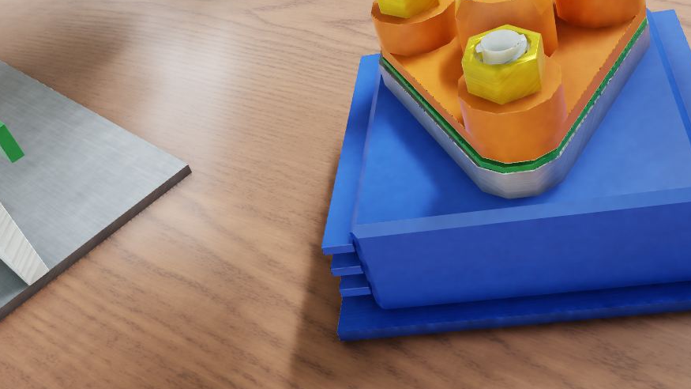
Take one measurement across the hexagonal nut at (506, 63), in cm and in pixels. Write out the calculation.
True size ≈ 3.3 cm
Endpoints: (464, 73), (544, 55)
Size in pixels = sqrt((544 - 464)^2 + (73 - 55)^2) = 82 px
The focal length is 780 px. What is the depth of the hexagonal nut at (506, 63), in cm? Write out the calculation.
Depth = focal length * true size / size in pixels = 780 * 3.3 / 82 = 31.4 cm
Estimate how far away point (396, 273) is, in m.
0.340
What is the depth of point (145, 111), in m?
0.550
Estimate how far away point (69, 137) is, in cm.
52.9
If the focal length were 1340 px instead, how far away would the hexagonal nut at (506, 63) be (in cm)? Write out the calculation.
Depth = focal length * true size / size in pixels = 1340 * 3.3 / 82 = 53.9 cm
